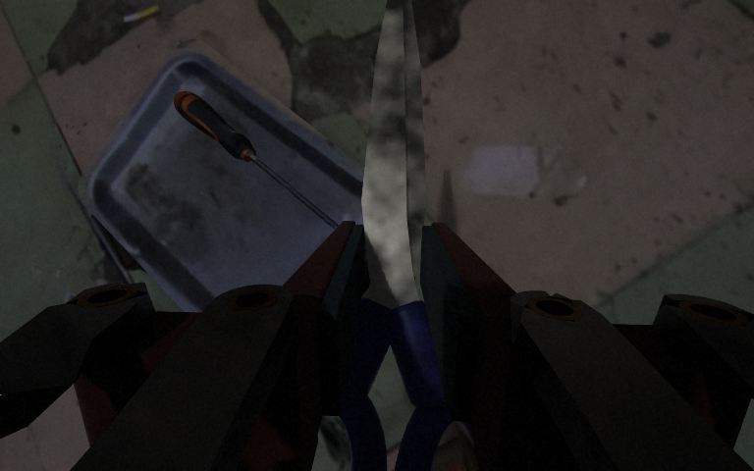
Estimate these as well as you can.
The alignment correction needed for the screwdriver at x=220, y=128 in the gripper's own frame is 0.17 m left and 0.05 m up.
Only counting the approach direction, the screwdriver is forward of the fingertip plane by 0.24 m.
